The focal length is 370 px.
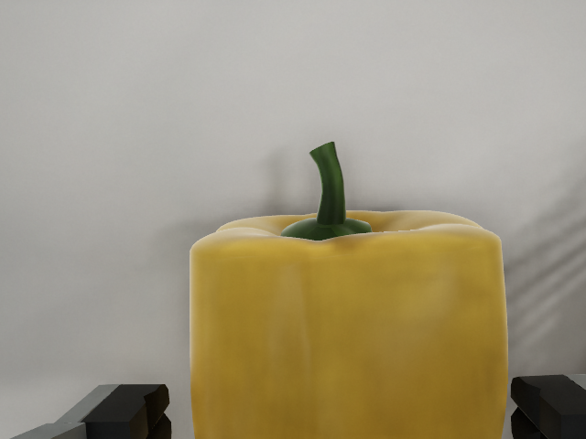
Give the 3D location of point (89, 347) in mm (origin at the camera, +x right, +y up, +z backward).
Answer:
(-59, -37, -110)

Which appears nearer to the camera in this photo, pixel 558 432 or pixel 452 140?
pixel 558 432

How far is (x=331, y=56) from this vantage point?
10.6 centimetres

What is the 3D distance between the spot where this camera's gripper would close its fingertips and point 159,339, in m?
0.055

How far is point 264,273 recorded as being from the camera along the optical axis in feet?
0.190

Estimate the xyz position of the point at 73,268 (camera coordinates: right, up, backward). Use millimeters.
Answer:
(-62, -14, -108)

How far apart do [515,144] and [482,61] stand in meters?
0.026

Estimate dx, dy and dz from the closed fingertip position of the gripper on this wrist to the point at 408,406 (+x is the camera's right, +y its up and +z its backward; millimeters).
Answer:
(8, 15, 30)

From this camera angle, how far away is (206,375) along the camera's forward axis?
6.1 centimetres

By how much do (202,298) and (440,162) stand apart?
0.081 metres

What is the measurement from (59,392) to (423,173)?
124mm

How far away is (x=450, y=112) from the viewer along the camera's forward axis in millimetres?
108

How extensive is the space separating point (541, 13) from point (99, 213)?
140 millimetres

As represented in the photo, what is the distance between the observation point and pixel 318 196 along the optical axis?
0.109m

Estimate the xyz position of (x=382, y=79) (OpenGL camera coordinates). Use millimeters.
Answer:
(26, 41, -107)

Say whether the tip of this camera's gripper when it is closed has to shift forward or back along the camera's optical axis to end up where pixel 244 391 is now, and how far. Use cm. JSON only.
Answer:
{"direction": "back", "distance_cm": 2.8}

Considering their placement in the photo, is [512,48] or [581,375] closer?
[581,375]

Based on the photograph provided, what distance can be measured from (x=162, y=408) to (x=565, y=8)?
0.500 ft

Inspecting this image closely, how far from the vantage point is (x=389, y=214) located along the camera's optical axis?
3.76 inches

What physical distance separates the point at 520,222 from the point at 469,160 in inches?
0.99

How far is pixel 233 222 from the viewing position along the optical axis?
91mm

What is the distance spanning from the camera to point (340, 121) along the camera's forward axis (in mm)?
107

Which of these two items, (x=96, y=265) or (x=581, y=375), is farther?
(x=96, y=265)

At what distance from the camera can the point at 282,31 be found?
0.105m

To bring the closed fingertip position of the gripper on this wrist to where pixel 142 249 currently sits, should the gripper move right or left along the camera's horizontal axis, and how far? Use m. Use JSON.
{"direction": "left", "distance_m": 0.053}
